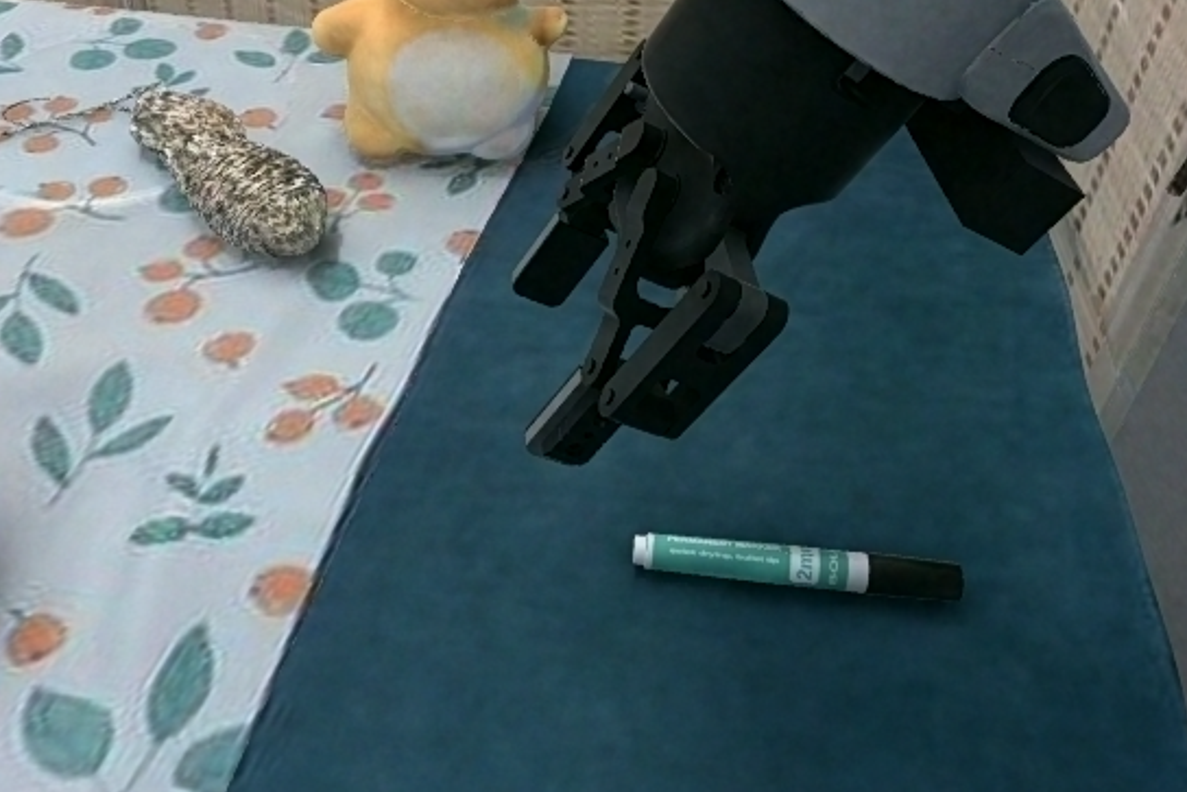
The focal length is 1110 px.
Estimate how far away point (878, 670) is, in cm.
44.6
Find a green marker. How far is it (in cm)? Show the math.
Pixel: (675, 559)
Edges: (635, 549), (867, 573)
Size in the image = √((867 − 635)² + (573 − 549)²) = 233 px
Physical size ≈ 9.8 cm
Depth = focal length × physical size / size in the image = 1110 × 9.8 / 233 = 46.7 cm
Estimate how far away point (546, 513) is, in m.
0.50
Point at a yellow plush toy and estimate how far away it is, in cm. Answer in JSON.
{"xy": [478, 57], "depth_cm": 65.9}
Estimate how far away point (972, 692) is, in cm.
44.1
